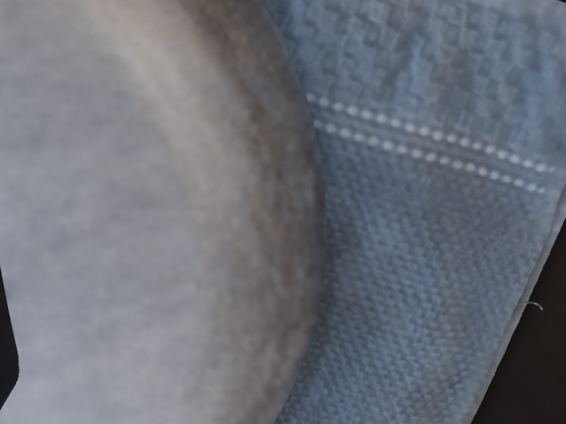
Are the camera and pixel column 66, row 232 separated by more than 40 centimeters?
no
What depth does the camera see pixel column 282, row 165 at? A rough figure will do.
16 centimeters
Tell me if pixel column 209, row 354 is beyond 20 centimeters from the camera.
no
Please tell me the depth of pixel column 203, row 317 as seen from the camera. A rough figure will do.
16 centimeters
Let me know the depth of pixel column 238, row 312. A rough figure will do.
16 centimeters
How long would a straight line from pixel column 160, row 407 to pixel column 203, row 317 be? A rough figure will do.
3 centimeters
If I'm looking through this camera, how far away is pixel column 220, row 38? A rough figure will do.
14 centimeters
